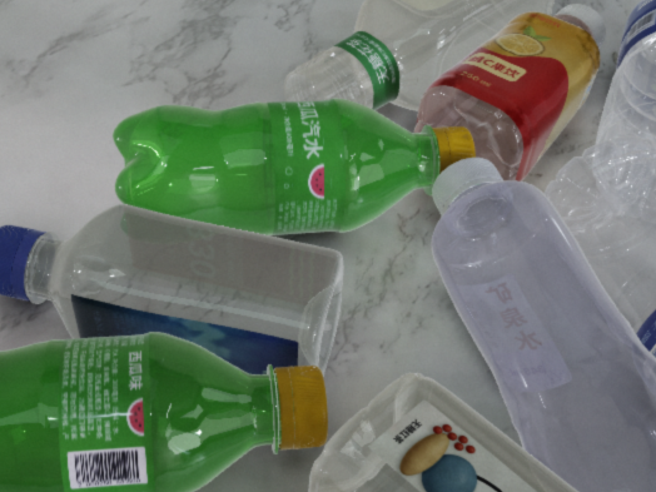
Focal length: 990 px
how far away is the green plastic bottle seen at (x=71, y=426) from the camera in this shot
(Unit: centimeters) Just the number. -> 32.6
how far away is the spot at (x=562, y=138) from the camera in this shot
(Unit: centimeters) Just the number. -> 52.6
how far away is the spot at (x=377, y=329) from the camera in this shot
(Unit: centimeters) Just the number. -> 43.2
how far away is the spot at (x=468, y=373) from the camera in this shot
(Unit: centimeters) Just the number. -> 41.8
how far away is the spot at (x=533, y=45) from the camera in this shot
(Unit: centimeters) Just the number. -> 50.0
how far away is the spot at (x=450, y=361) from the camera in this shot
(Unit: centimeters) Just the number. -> 42.2
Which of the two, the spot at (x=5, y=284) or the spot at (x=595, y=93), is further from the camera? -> spot at (x=595, y=93)
